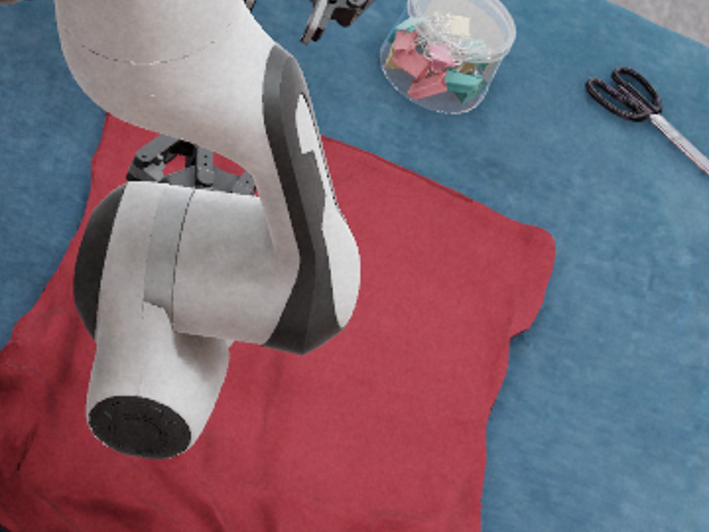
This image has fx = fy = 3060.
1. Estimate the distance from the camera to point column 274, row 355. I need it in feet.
I'd say 7.8 ft.
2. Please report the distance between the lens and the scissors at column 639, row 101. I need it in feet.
9.2 ft.
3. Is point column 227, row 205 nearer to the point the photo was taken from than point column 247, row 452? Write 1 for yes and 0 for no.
1
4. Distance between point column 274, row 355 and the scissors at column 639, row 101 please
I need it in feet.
Roughly 1.9 ft in a straight line.
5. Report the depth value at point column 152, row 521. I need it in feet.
The depth is 7.3 ft.
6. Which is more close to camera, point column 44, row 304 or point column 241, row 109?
I'd say point column 241, row 109.
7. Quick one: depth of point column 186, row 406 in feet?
Somewhere near 6.6 ft.
